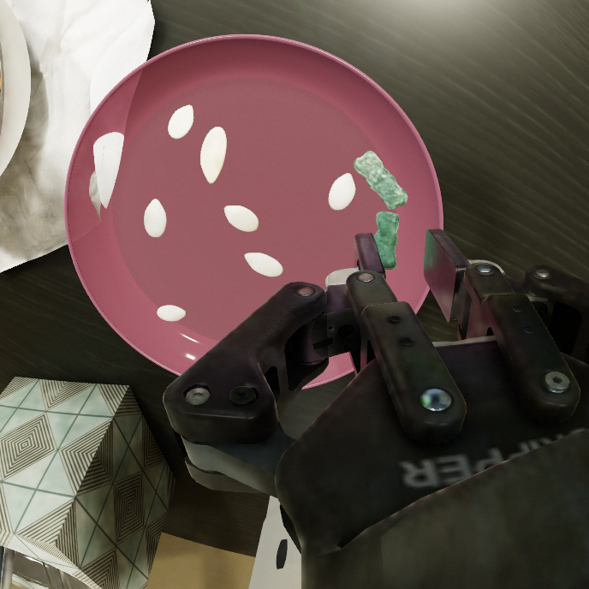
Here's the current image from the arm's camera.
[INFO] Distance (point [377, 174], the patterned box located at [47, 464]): 24.2 cm
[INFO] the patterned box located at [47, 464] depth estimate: 20.3 cm
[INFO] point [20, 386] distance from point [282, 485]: 28.4 cm
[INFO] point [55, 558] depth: 16.8 cm
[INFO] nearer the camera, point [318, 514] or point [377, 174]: point [318, 514]
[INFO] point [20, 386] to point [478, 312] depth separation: 15.7 cm
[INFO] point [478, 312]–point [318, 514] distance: 7.3 cm
